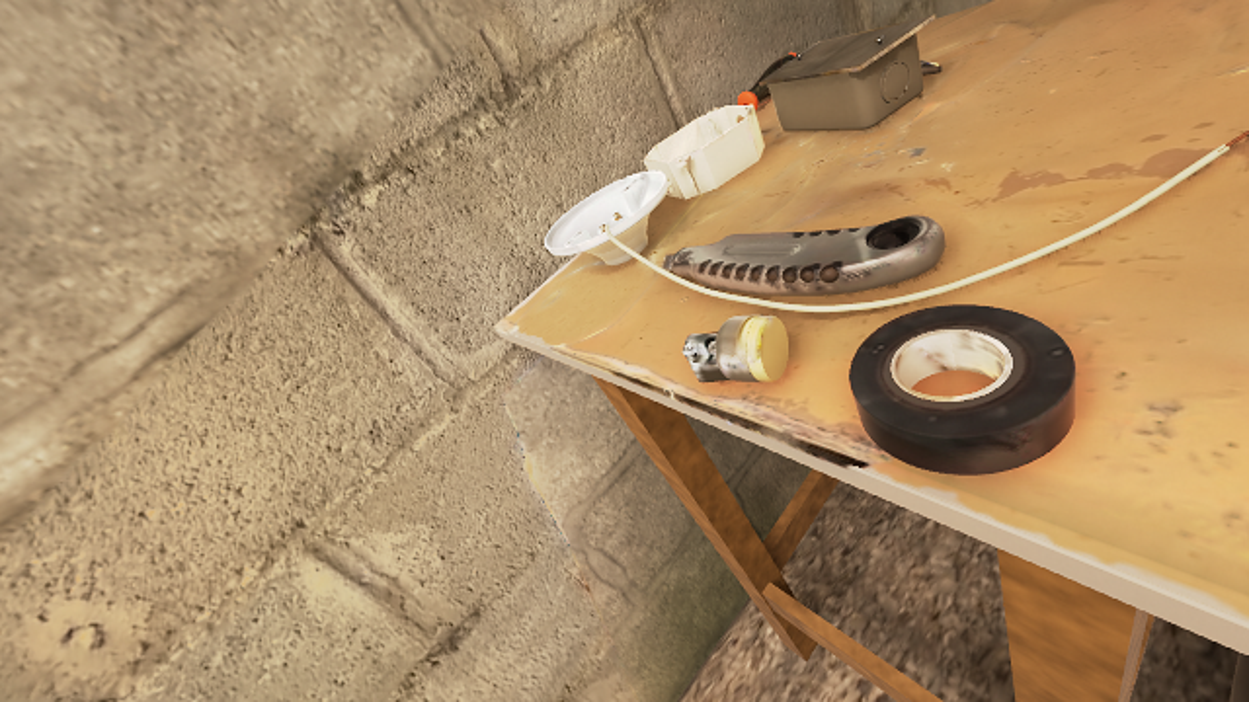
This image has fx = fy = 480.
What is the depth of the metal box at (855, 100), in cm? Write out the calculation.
Physical size ≈ 4.1 cm
Edges: (845, 72), (865, 128)
Apparent size = √((865 - 845)² + (128 - 72)²) = 59 px
Distance = focal length · physical size / apparent size = 480 · 4.1 / 59 = 33.4 cm
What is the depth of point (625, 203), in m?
0.402
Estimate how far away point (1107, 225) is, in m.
0.184
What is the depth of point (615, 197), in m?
0.409
